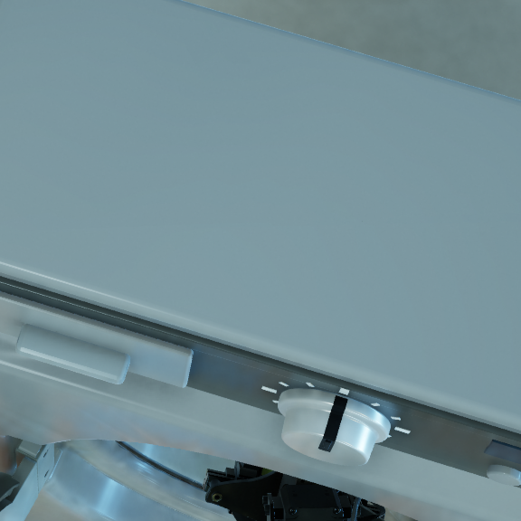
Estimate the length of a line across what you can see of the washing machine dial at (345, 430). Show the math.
True size ~ 4.6 cm
Edges: (283, 415), (383, 440)
Size in the image = sqrt((383 - 283)**2 + (440 - 415)**2) = 103 px
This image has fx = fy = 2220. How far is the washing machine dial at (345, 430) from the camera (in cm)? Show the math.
Depth = focal length * true size / size in the image = 2220 * 4.6 / 103 = 99.1 cm
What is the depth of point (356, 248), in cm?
93.7
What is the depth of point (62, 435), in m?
1.096
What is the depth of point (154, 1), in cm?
97.0
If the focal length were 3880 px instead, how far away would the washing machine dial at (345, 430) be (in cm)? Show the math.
Depth = focal length * true size / size in the image = 3880 * 4.6 / 103 = 173.3 cm
